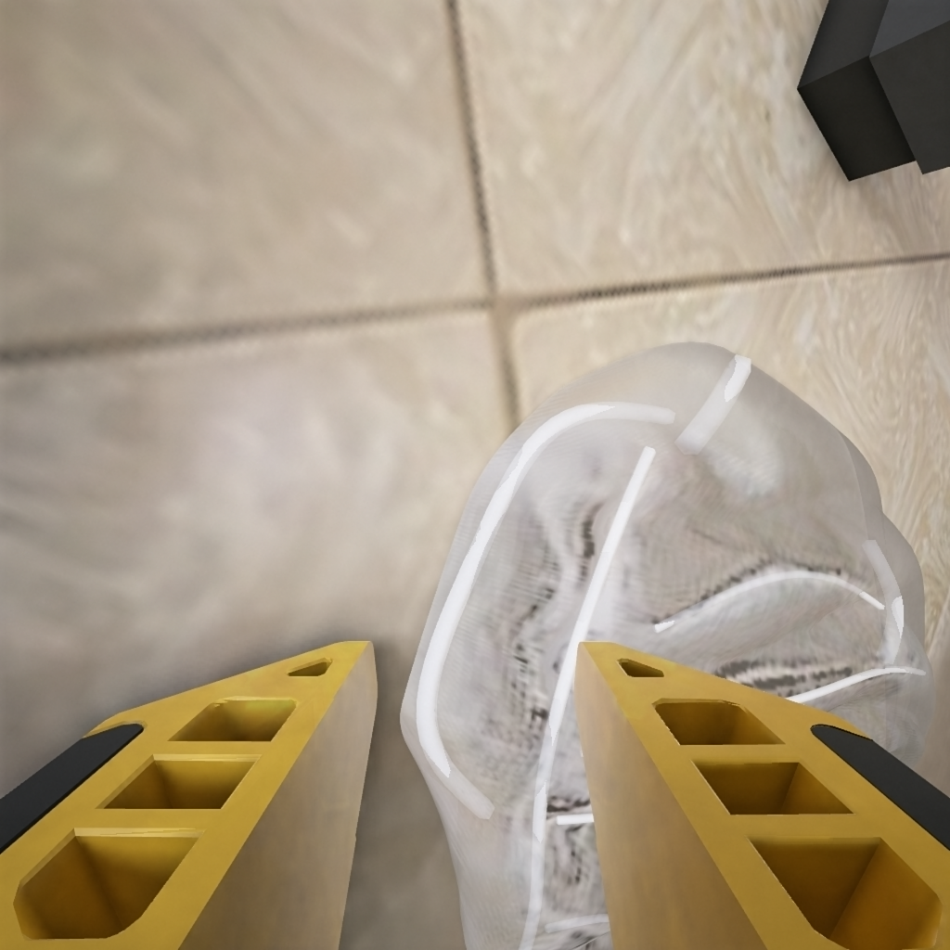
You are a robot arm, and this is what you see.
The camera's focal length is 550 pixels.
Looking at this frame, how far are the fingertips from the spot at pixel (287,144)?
I'd put it at 87 millimetres.
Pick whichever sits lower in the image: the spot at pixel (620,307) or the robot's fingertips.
The robot's fingertips are lower in the image.
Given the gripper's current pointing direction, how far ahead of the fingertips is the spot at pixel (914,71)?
95 millimetres or so.
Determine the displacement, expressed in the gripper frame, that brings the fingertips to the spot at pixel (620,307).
Looks like 33 millimetres to the right, 49 millimetres up and 58 millimetres forward.
